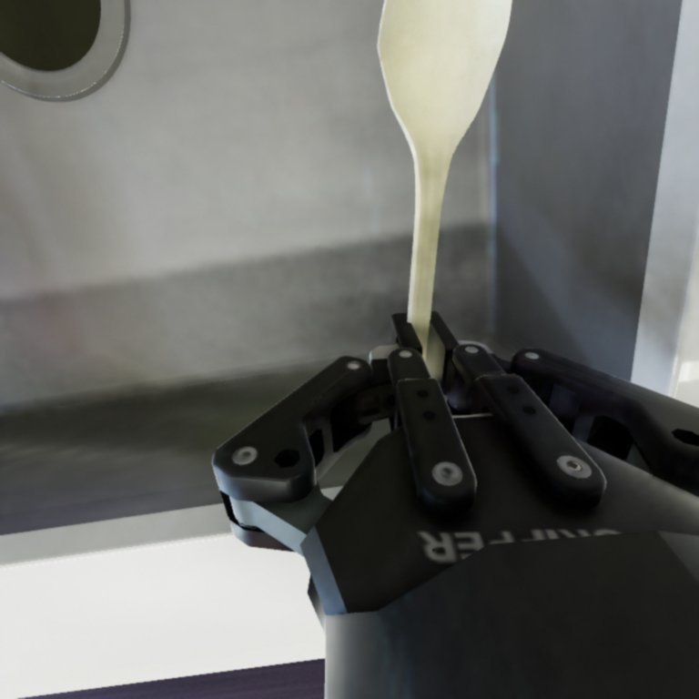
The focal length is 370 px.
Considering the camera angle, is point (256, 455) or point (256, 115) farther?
point (256, 115)

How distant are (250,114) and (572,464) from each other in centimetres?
27.0

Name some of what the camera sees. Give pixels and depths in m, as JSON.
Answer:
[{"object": "spoon", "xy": [461, 55], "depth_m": 0.117}]

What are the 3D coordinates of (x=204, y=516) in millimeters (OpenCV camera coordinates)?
(-65, 75, 165)

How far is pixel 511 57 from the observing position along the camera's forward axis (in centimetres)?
21.5

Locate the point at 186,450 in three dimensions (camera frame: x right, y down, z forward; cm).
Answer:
(-9.9, 6.1, 22.2)

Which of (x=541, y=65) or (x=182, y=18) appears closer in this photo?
(x=541, y=65)

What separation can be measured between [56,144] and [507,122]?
29.5cm

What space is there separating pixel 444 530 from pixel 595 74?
0.621 feet

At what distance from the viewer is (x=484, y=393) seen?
0.335ft

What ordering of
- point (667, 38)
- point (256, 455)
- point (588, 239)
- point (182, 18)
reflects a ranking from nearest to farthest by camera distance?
point (256, 455) < point (667, 38) < point (588, 239) < point (182, 18)

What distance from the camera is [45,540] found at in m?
0.167

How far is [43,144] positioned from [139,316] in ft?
0.413

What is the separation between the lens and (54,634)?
172 mm

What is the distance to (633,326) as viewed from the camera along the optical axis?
0.502 ft

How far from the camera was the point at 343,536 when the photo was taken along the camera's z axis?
0.070 metres

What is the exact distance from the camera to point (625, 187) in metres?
0.146

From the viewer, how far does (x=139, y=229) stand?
267 mm
